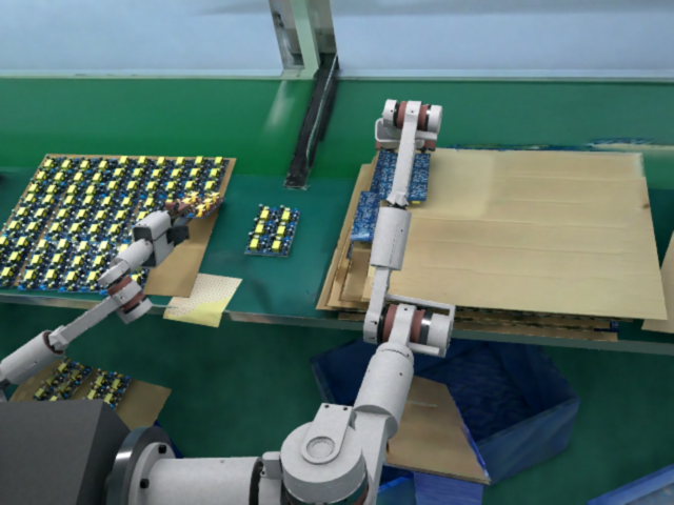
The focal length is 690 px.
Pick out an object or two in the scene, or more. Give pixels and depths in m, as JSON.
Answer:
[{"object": "circuit panel", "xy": [106, 379], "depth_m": 1.803}, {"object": "cardboard", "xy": [552, 321], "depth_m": 1.214}, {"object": "long black bracket", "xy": [304, 162], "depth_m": 1.619}]

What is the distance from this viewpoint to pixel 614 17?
1.579 meters

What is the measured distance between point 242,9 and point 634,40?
95.4 centimetres

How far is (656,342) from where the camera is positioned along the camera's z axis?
122.0 centimetres

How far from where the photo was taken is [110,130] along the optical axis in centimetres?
180.1

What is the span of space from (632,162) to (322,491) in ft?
3.303

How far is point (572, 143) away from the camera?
1558 mm

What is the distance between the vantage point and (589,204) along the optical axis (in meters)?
1.311

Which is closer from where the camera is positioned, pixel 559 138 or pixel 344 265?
pixel 344 265

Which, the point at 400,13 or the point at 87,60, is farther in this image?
the point at 87,60

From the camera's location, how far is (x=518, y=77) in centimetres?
171.3

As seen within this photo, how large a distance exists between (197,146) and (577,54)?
962 mm

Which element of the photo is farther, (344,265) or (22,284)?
(22,284)

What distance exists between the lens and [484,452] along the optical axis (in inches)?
64.40

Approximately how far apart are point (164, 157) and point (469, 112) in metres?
0.757

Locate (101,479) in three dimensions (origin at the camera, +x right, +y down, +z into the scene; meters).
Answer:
(-0.251, 0.242, 0.732)

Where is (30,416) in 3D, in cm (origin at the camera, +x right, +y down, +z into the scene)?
(-33.4, 17.8, 74.5)

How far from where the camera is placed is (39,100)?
1.929m
